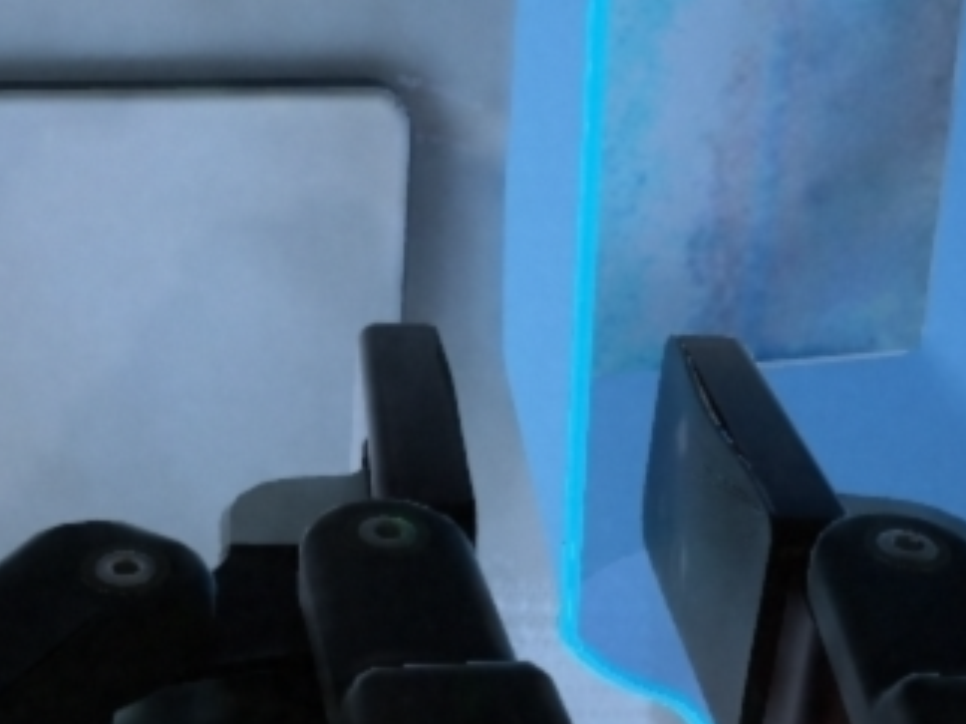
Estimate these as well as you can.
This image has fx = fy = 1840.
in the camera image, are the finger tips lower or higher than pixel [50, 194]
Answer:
lower
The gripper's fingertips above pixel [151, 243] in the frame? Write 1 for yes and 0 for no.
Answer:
0
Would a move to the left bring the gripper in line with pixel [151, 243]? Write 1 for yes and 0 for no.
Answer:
1
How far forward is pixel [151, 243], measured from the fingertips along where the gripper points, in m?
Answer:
0.032 meters
